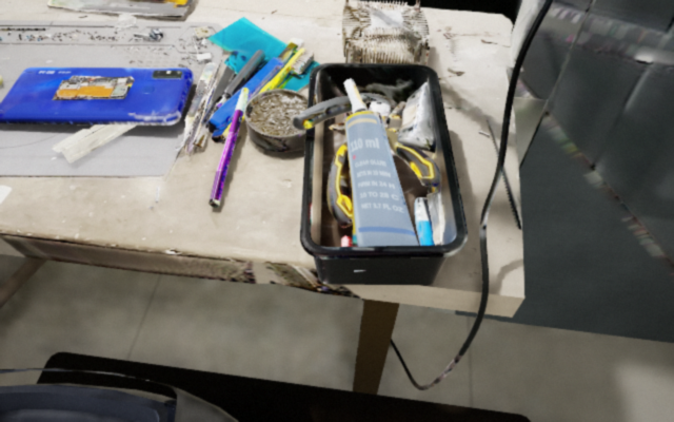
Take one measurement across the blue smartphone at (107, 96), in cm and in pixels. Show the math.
True size ≈ 16.5 cm
Opposite edges: (5, 96), (188, 96)
Apparent size = 188 − 5 = 183 px
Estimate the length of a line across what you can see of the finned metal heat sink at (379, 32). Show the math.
True size ≈ 8.4 cm
Opposite edges: (342, 32), (428, 32)
Apparent size = 428 − 342 = 86 px
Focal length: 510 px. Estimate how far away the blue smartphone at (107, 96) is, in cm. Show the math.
Distance = focal length × true size ÷ apparent size = 510 × 16.5 ÷ 183 = 46.0 cm
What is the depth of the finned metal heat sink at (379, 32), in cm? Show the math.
Distance = focal length × true size ÷ apparent size = 510 × 8.4 ÷ 86 = 49.8 cm
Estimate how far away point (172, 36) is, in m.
0.54
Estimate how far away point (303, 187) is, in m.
0.35
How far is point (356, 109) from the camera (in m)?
0.39
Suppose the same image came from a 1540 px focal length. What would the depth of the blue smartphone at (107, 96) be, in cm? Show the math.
Distance = focal length × true size ÷ apparent size = 1540 × 16.5 ÷ 183 = 138.9 cm
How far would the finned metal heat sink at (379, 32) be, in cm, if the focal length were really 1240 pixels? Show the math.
Distance = focal length × true size ÷ apparent size = 1240 × 8.4 ÷ 86 = 121.1 cm
